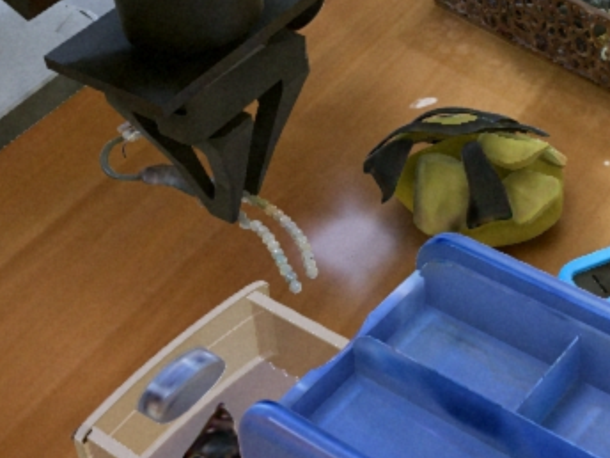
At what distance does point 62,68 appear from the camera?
1.575ft

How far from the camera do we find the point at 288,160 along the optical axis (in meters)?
0.833

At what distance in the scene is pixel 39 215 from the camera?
2.657 feet

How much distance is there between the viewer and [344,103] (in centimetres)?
87.8

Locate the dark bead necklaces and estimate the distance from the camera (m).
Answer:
[226,448], 0.634 m

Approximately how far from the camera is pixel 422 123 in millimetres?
721

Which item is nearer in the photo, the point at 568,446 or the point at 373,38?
the point at 568,446

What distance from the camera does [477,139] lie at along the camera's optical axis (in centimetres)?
75.7

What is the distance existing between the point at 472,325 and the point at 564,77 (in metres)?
0.397

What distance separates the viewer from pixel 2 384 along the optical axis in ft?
2.297

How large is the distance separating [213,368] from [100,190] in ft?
0.745

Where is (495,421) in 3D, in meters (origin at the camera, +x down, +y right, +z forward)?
(0.073, 0.072, 0.472)

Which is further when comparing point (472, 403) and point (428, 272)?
point (428, 272)

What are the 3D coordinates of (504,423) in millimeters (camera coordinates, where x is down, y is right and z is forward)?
(73, 75, 469)

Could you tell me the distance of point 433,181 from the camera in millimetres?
733

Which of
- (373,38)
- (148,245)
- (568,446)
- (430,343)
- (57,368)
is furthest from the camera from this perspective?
(373,38)

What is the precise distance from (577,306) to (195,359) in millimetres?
226

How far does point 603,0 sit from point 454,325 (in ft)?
1.405
